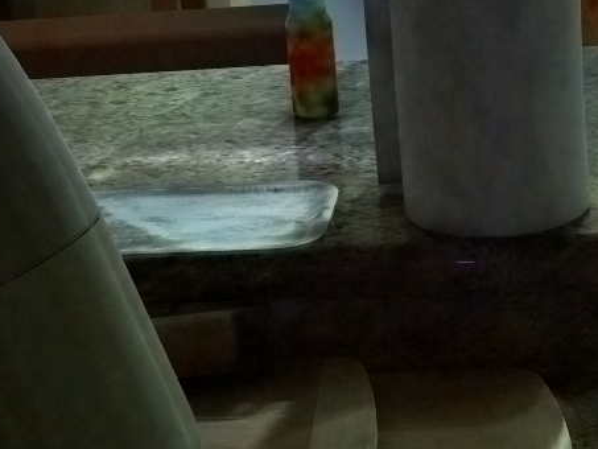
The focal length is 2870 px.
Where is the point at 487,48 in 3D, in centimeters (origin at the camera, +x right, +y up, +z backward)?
(12.9, 12.0, -195.7)

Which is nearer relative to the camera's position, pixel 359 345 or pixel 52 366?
pixel 52 366

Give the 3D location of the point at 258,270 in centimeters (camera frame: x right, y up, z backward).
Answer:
(-2.9, -3.2, -201.2)

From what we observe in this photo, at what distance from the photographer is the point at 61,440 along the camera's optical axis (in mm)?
865

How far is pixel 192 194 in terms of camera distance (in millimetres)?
2135

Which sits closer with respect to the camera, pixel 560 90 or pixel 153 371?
pixel 153 371

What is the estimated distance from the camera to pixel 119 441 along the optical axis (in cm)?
87.5

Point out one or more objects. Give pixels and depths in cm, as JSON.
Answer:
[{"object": "shallow tray", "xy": [289, 204], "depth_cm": 210.0}, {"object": "spice bottle", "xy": [313, 13], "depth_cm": 229.4}, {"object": "paper towel roll", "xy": [466, 93], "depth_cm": 196.9}]

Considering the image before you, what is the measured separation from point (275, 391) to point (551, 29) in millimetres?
312

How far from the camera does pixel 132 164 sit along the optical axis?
7.345 ft

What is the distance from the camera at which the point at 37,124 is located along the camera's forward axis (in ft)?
2.892

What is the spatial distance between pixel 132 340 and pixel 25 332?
42 mm

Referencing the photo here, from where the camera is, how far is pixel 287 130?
2.295 metres

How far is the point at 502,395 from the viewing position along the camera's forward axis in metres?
1.983

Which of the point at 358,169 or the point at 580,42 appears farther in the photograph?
the point at 358,169

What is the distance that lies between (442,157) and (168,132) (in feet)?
1.253

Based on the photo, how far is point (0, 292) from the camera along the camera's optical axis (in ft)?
2.812

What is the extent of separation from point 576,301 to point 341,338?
0.170 meters
